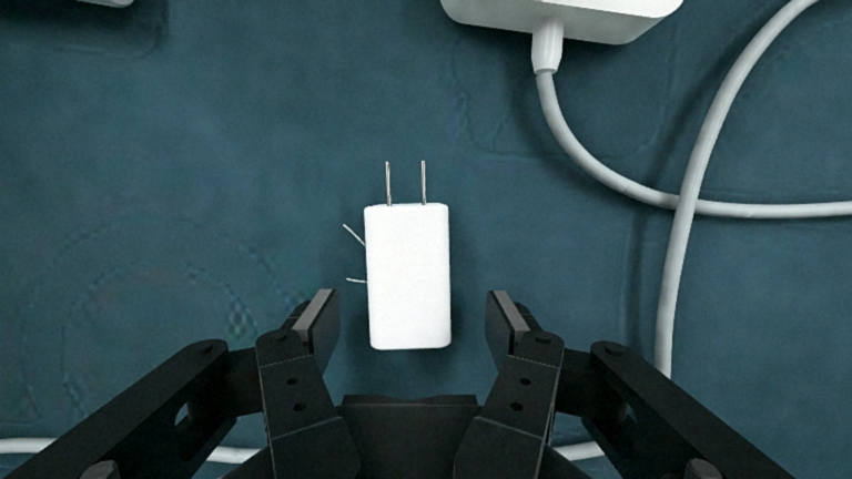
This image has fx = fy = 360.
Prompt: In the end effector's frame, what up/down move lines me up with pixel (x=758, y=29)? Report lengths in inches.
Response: 4.7 inches up

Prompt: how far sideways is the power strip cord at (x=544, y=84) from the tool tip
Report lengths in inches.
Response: 2.2 inches right

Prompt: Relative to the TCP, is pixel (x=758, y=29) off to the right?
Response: yes

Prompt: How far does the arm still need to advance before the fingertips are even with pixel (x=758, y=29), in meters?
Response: 0.041 meters

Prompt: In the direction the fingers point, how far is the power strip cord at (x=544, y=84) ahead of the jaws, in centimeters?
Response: 2.1 centimeters

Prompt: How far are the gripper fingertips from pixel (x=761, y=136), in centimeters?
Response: 18.2 centimeters

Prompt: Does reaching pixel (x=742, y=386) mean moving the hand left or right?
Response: right

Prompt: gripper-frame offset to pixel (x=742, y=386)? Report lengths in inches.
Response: 6.6 inches right; 2.0 inches down; 0.7 inches forward

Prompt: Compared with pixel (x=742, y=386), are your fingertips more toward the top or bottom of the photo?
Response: top

